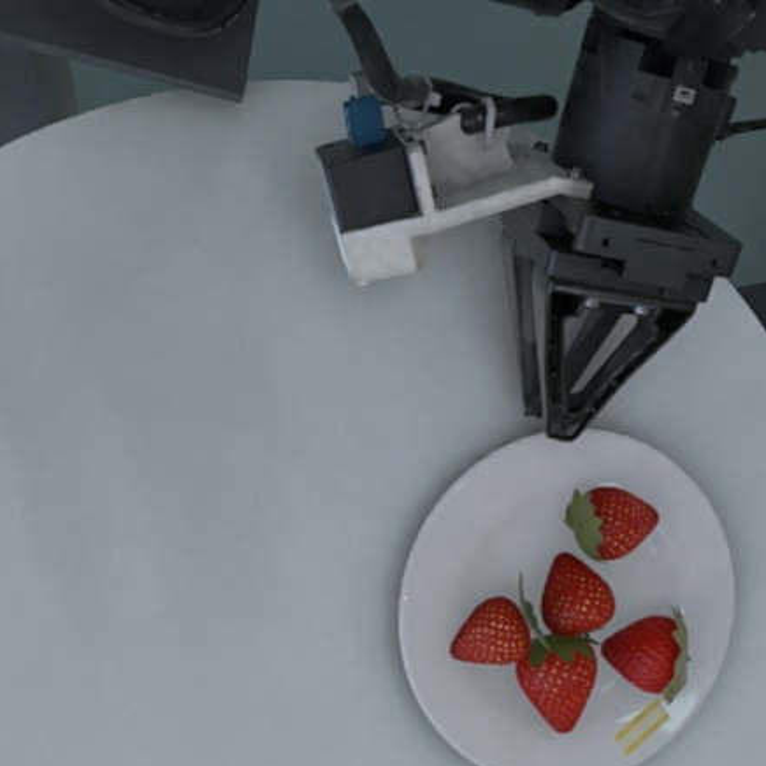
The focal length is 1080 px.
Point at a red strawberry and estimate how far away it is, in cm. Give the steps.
Position in the image: (638, 650)
Endpoints: (628, 681), (685, 624)
Size in the image = sqrt((685 - 628)^2 + (681 - 624)^2) = 81 px
Actual size ≈ 3.5 cm
Depth = focal length * actual size / size in the image = 1080 * 3.5 / 81 = 46.7 cm
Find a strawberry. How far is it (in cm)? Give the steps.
Position in the image: (599, 515)
Endpoints: (567, 504), (642, 541)
Size in the image = sqrt((642 - 567)^2 + (541 - 504)^2) = 84 px
Actual size ≈ 3.6 cm
Depth = focal length * actual size / size in the image = 1080 * 3.6 / 84 = 46.3 cm
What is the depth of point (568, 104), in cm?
39.3
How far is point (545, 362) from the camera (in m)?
0.420
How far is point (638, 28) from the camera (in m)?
0.364
